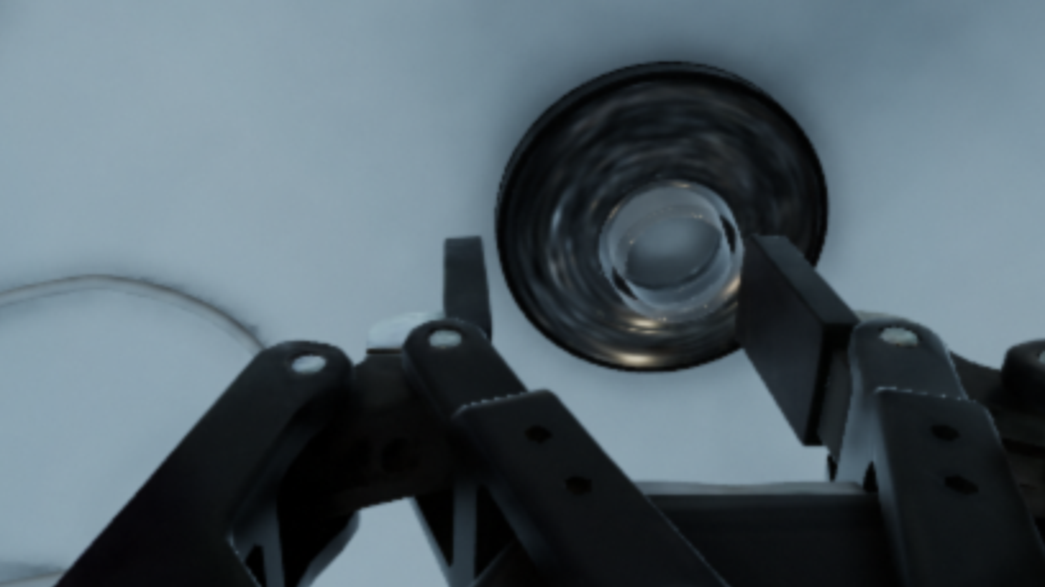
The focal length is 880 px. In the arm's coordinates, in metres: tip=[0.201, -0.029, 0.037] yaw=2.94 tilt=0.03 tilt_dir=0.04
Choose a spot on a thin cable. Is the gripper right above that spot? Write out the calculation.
Thin cable: at (185, 301)
Spot straight below the gripper: (585, 214)
Error right in the image ~ -0.096 m
Error up in the image ~ -0.027 m
Image right, in the arm's axes = (cos(yaw), sin(yaw)) = (cos(2.94), sin(2.94)) = (-0.980, 0.200)
Image up, in the arm's axes = (-sin(yaw), cos(yaw)) = (-0.200, -0.980)
Move = error right * image right + error up * image up = -0.096 * (-0.980, 0.200) + (-0.027) * (-0.200, -0.980) = (0.099, 0.007) m
Target = tip + move = (0.201, -0.029) + (0.099, 0.007) = (0.300, -0.022) m
Length of the move = sqrt(0.099**2 + 0.007**2) = 0.099 m
Lined up (within 0.02 m)? 0.099 >= 0.02, so no
